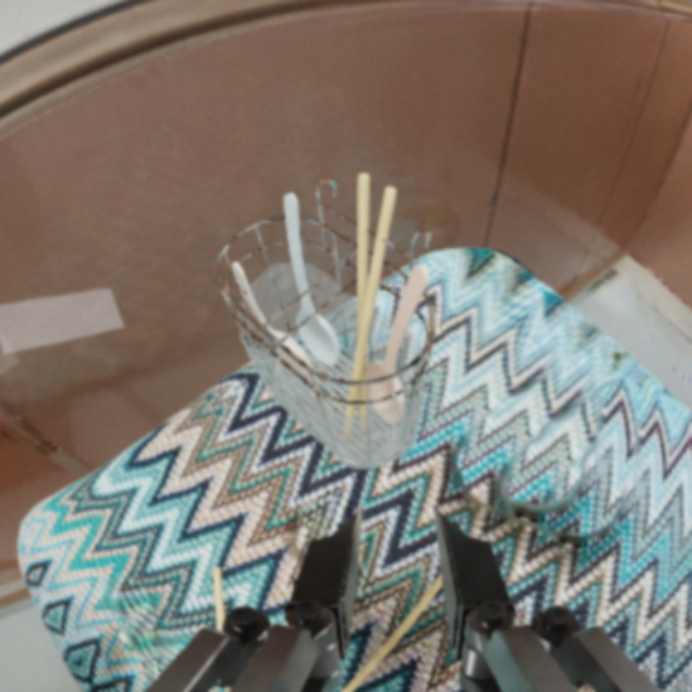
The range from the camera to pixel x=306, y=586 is 8.8 cm.
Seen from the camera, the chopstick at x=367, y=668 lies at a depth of 23.2 cm.
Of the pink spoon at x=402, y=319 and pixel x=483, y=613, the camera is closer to pixel x=483, y=613.
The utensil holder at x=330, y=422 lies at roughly 24.8 cm from the camera.
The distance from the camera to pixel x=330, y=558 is 9.9 cm.
